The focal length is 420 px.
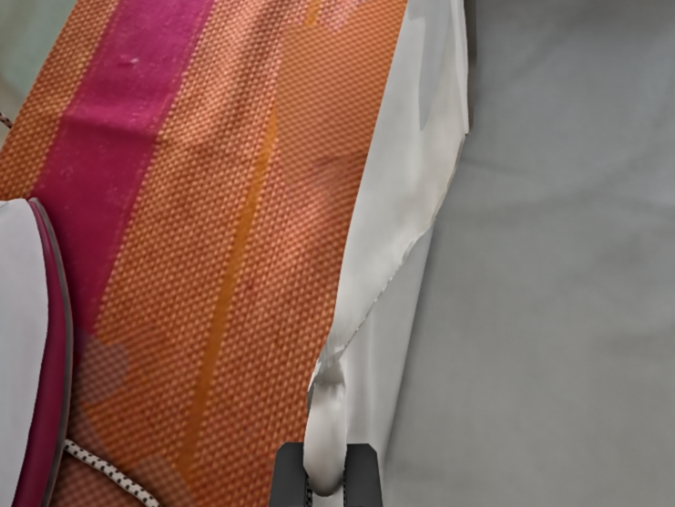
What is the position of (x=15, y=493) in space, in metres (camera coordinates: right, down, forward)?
(-0.186, 0.139, 0.242)

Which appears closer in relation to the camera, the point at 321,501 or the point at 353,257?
the point at 353,257

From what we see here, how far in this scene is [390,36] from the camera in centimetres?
36.1

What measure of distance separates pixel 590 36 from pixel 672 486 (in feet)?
1.117

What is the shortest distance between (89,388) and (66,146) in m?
0.188

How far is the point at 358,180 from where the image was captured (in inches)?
12.83

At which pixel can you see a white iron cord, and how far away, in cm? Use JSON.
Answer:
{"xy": [86, 459], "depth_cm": 26.7}

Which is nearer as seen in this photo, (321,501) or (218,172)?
(321,501)

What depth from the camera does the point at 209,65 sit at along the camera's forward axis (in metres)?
0.351

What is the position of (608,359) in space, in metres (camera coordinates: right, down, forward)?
(0.184, 0.072, 0.286)

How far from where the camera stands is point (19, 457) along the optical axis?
0.793ft

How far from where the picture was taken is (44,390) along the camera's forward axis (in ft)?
0.848

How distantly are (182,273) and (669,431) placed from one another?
34.7 cm

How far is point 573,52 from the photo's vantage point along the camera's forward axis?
13.84 inches

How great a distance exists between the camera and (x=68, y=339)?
0.919ft

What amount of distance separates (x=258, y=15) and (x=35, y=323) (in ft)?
0.968

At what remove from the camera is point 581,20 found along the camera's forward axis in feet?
1.173

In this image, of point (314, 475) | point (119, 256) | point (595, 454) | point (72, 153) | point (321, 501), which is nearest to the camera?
point (314, 475)
